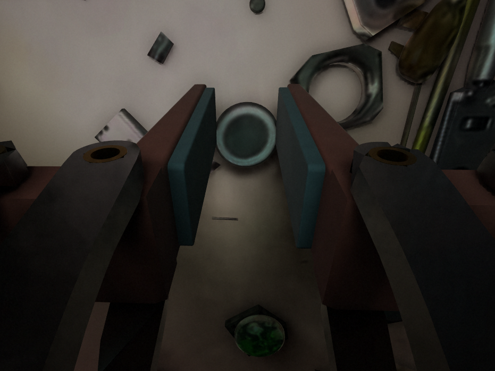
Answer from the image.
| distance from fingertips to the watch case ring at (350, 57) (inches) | 2 |
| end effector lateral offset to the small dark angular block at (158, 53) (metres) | left: 0.04 |
